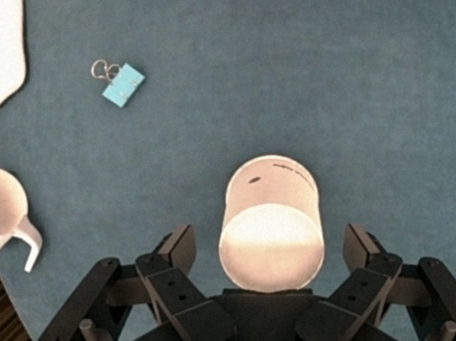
Query: How far is pixel column 340, row 37 beyond where the jaws currently end, along the gripper axis?
Result: About 65 mm, forward only.
Query: Along the gripper's forward direction, how far do the fingertips have left to the blue binder clip?
Result: Approximately 56 mm.
Query: How much higher or lower than the tool line is the blue binder clip, as seen by the wrist camera?
Result: Estimate: 107 mm up.
Query: What is the current distance between the fingertips and pixel column 383, row 203?
Result: Estimated at 117 mm.
Query: To center pixel column 340, row 37 on the gripper's axis, what sideways and vertical motion is required?
Result: Roughly 53 mm to the right and 133 mm up.
